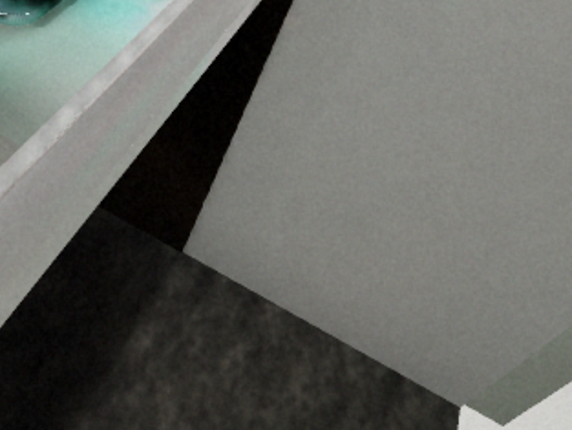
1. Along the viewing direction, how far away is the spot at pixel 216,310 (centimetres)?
About 142.1 cm
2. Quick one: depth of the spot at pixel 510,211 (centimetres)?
About 113.2 cm
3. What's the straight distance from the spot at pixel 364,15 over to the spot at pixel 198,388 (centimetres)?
About 76.9 cm
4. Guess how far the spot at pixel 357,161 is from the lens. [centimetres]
About 115.8 cm
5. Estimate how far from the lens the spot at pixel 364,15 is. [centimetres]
About 97.0 cm
